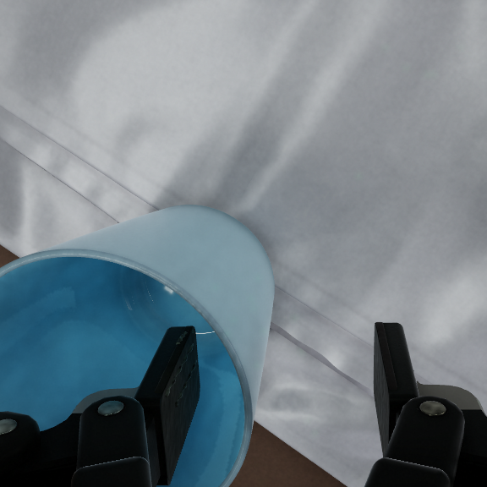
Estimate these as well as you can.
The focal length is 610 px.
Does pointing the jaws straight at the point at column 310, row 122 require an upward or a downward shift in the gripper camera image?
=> up
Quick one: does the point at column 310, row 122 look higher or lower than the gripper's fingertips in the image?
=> higher
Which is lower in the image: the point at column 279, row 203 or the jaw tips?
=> the jaw tips
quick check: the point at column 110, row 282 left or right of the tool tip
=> left
